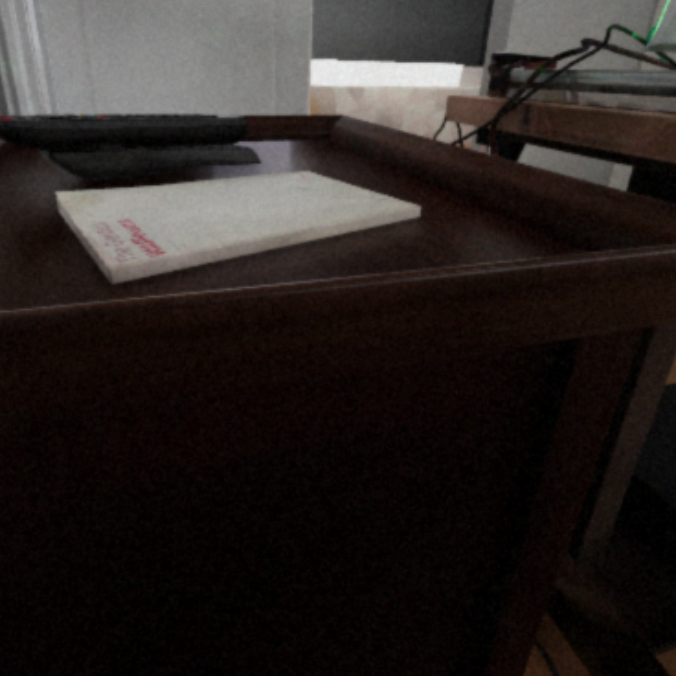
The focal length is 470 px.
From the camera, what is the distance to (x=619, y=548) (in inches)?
31.11

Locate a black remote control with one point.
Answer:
(109, 131)

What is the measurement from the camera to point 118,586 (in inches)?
8.67

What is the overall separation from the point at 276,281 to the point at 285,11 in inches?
62.28

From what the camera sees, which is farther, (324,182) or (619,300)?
(324,182)

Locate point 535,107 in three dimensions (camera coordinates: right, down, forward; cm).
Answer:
(23.2, -27.8, 54.1)

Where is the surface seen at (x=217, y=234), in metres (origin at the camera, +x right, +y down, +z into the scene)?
(-0.061, -0.053, 0.225)

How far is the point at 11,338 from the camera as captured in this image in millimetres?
111

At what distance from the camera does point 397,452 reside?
0.240 metres

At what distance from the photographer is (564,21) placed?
1763 millimetres

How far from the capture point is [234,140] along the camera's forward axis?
0.398 metres

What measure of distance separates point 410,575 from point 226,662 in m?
0.108

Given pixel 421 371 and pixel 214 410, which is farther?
pixel 421 371

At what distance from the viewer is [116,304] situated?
11.7 cm

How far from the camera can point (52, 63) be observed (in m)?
1.234

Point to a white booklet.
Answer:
(199, 234)

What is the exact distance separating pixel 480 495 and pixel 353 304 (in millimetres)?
182

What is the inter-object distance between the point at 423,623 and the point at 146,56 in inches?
62.62

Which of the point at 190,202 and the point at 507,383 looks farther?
the point at 190,202
